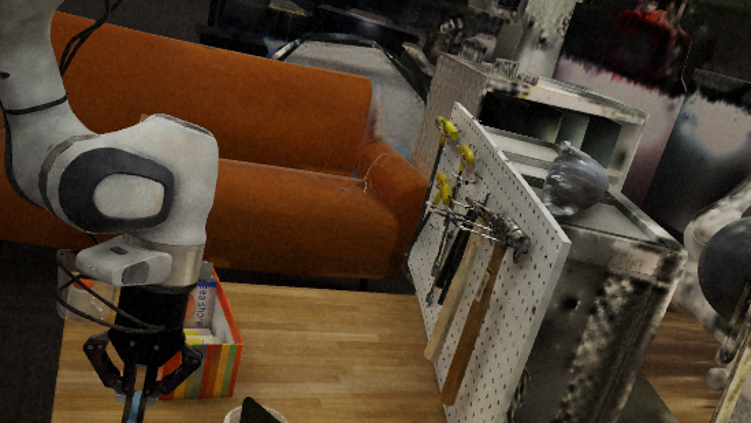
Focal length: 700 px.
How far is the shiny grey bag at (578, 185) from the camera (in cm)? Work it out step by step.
Physical size ≈ 10.2 cm
Edges: (547, 171), (603, 197)
Size in the image = √((603 - 547)² + (197 - 171)²) = 62 px
Depth = focal length × physical size / size in the image = 700 × 10.2 / 62 = 115.2 cm
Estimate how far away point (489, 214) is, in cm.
106.7
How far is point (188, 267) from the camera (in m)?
0.78
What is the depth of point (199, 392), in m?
1.03
